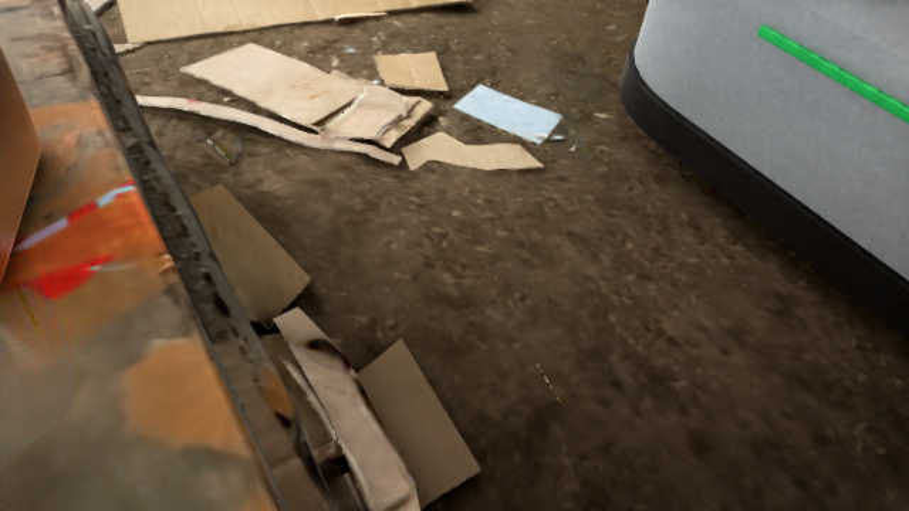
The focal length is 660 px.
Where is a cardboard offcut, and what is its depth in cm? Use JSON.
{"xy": [449, 151], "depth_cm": 75.7}
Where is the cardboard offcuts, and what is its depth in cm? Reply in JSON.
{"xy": [334, 393], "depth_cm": 44.4}
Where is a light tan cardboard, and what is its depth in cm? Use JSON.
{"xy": [321, 94], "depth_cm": 79.1}
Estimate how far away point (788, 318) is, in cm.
61.6
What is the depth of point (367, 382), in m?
0.485
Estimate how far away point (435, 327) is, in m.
0.544
